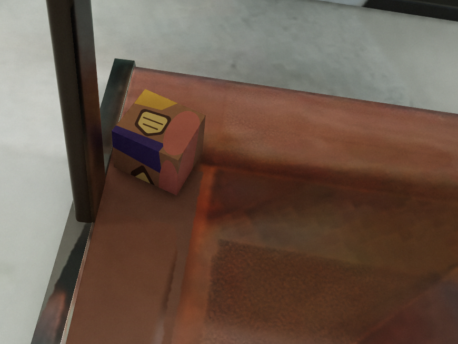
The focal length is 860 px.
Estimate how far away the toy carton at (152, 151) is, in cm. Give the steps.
Real size ≈ 10.2 cm
Edges: (140, 179), (174, 102)
Size in the image = √((174 − 140)² + (179 − 102)²) = 84 px
Distance from the camera = focal length × real size / size in the image = 860 × 10.2 / 84 = 104.4 cm
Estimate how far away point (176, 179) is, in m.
0.996
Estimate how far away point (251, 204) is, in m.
1.020
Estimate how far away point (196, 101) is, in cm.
111.2
